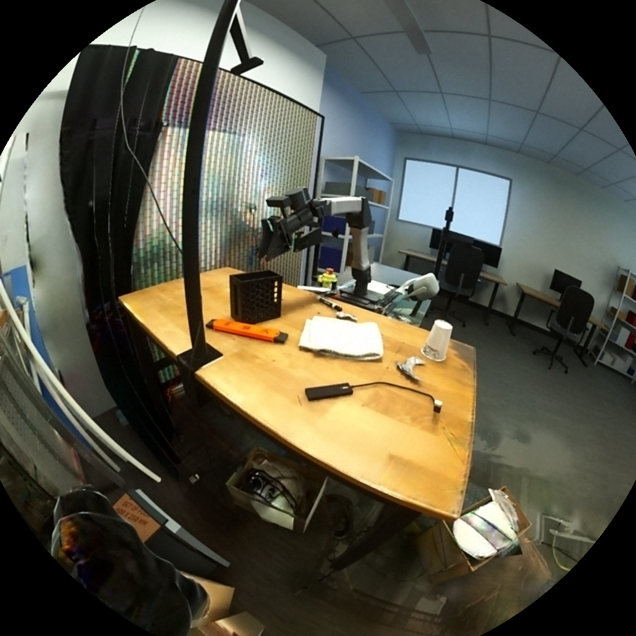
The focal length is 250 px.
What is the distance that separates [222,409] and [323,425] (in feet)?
4.010

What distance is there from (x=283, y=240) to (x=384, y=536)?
80.2cm

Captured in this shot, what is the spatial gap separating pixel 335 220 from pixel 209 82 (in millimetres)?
2305

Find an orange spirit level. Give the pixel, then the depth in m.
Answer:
[257, 332], 0.619 m

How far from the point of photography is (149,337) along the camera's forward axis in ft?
2.143

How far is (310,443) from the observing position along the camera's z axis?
356 mm

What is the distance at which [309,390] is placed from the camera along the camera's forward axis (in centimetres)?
45.7

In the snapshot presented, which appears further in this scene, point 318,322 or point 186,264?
point 318,322

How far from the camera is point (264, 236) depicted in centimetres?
69.3

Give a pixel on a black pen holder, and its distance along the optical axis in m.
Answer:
(250, 287), 0.638 m

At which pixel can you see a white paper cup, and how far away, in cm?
(436, 348), 60.0 cm

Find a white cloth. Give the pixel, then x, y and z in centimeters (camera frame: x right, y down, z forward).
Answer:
(336, 345), at (4.7, 6.7, 61.1)

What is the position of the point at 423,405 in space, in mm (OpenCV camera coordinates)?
(218, 180, 454)

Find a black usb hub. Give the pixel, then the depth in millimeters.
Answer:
[325, 394], 453 millimeters

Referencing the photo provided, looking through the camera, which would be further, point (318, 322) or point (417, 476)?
point (318, 322)

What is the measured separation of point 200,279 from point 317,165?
4.930 feet

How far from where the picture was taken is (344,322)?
74.6cm

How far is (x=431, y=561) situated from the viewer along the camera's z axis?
585mm

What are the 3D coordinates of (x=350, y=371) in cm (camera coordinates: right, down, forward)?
(7.4, 12.0, 54.4)

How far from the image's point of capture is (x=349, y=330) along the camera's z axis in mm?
696

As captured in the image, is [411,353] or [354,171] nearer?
[411,353]

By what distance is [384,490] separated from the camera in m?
0.284
